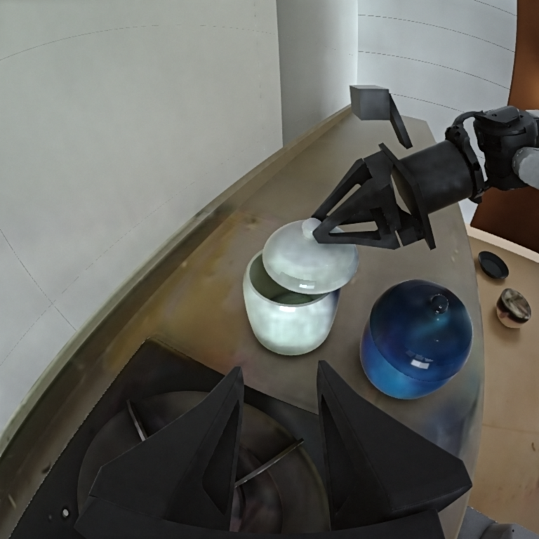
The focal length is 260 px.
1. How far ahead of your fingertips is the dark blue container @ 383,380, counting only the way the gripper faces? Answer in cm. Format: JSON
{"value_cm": 10.4}
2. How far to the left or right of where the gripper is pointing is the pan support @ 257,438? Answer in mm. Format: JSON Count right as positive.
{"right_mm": -17}
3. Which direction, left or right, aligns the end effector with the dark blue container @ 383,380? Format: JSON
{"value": "right"}
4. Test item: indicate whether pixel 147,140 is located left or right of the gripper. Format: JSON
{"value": "left"}
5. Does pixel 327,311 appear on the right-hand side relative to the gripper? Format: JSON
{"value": true}
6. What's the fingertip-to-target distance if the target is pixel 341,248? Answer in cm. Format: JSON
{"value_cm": 17.5}
